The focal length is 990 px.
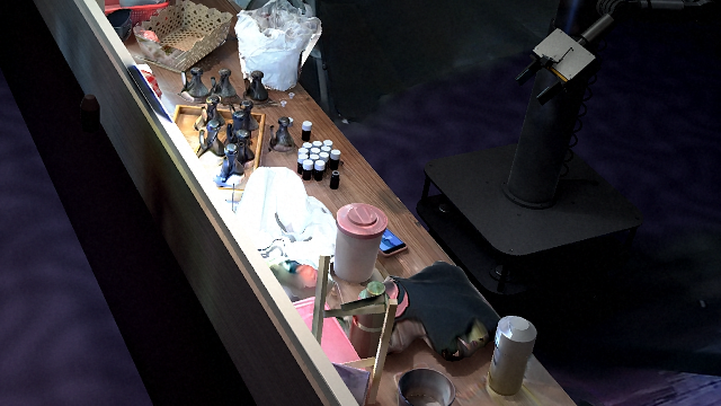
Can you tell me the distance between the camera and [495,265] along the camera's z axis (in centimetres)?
319.0

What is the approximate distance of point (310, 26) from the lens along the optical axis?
2.98m

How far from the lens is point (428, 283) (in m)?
2.25

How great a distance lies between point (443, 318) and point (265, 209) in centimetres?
52.8

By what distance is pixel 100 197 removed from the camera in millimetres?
2995

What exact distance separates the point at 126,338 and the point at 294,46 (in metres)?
1.03

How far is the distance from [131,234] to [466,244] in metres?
1.12

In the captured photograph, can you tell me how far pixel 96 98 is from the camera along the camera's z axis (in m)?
2.63

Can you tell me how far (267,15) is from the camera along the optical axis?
3.07 m

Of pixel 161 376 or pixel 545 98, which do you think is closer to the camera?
pixel 545 98

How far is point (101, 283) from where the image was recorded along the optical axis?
10.554ft

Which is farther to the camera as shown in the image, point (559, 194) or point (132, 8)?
point (559, 194)

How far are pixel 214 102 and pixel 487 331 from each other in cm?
101.6

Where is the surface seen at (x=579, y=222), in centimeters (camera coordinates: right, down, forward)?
(70.3, 6.3, 318.0)

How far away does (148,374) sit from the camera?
2874 mm

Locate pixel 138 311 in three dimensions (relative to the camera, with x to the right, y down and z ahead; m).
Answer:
(-0.638, 0.312, 2.839)
